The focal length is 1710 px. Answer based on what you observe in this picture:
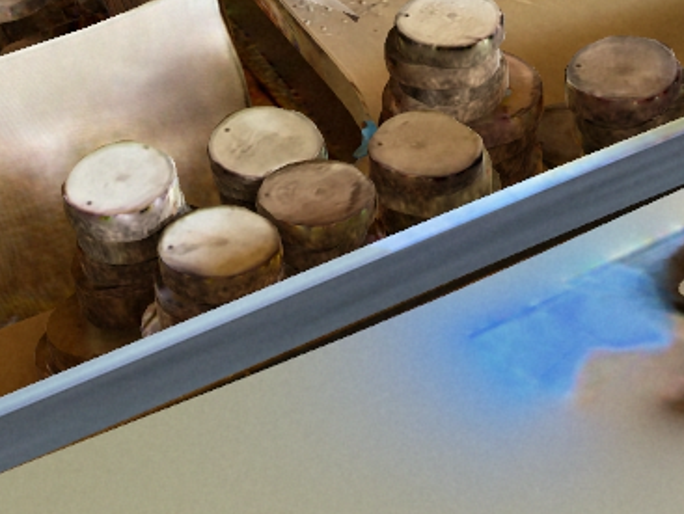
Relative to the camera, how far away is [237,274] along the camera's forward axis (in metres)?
0.581

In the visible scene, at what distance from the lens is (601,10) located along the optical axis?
85.4 cm

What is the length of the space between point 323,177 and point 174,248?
6.1 cm

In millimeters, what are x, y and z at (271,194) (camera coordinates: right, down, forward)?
(-25, -22, 610)

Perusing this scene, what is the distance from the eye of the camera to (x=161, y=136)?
0.758m

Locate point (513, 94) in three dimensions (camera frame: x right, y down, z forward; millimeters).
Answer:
(69, -66, 690)

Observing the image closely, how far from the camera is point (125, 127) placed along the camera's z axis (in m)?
0.751

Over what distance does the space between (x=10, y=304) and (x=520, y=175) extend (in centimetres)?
22.8

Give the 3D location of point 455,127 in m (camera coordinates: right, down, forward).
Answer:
(0.040, -0.046, 0.609)

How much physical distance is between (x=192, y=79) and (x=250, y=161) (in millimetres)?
142

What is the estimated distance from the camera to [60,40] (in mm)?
738

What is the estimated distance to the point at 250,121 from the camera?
645 millimetres

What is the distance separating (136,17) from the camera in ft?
2.459

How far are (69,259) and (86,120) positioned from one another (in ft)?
0.204

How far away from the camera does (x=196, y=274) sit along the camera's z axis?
58.2cm

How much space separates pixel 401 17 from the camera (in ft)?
2.165
